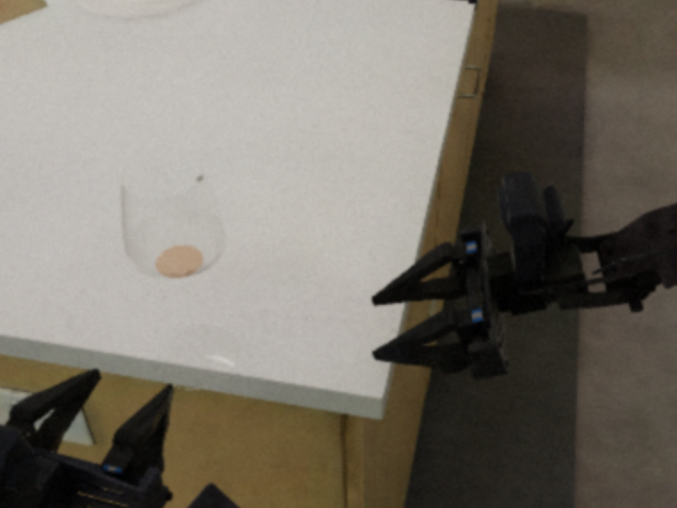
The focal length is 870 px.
(1) Need to know the nearer one: the wine glass at (x=173, y=225) or point (x=63, y=252). Answer in a sentence.
Solution: Of the wine glass at (x=173, y=225) and point (x=63, y=252), the lower depth value goes to the wine glass at (x=173, y=225).
(2) Does point (x=4, y=293) lie farther from the camera than point (x=294, y=164)? (yes/no)
Solution: no
(3) Compute the depth of point (x=346, y=221) in camera coordinates. Answer in a sentence.
Solution: Along the camera's viewing axis, point (x=346, y=221) is 96.8 cm out.
(4) What depth does the camera see point (x=448, y=11) at? Answer in a sentence.
Solution: Point (x=448, y=11) appears at a camera distance of 131.3 cm.
